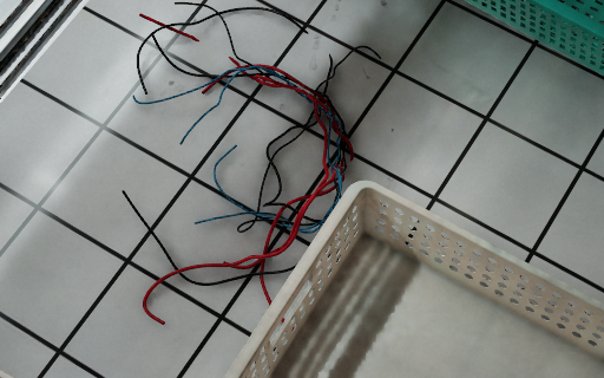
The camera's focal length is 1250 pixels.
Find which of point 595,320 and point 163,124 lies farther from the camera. point 163,124
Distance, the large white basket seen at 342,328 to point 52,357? 25.0 cm
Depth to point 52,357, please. 106.7 cm
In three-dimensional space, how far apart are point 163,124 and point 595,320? 43.4 cm
